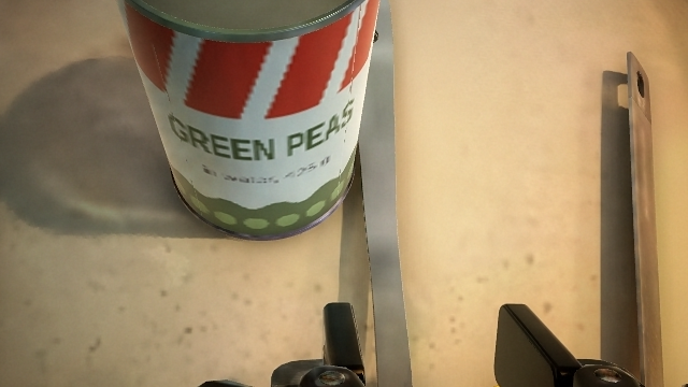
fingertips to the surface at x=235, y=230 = 0.056 meters to the left, then 0.009 meters up, then 0.077 meters forward
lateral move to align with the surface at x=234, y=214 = 0.055 meters to the left
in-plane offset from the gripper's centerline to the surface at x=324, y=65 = 0.025 meters to the left, then 0.071 meters up
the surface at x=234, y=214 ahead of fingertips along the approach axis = 0.066 meters
